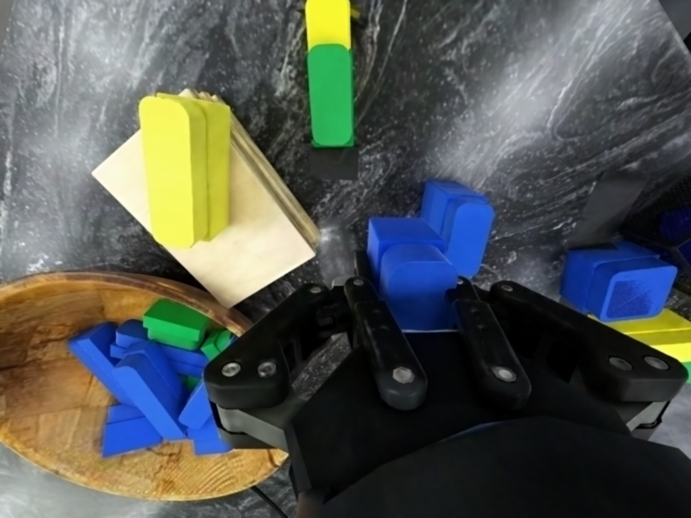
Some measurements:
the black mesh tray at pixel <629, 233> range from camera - 12.0 in.
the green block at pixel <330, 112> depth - 7.8 in.
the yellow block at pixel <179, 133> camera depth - 6.6 in.
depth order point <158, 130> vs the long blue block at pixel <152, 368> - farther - The long blue block at pixel <152, 368>.
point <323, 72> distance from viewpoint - 7.4 in.
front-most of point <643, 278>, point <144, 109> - Point <144, 109>.
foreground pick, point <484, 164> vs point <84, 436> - Point <484, 164>.
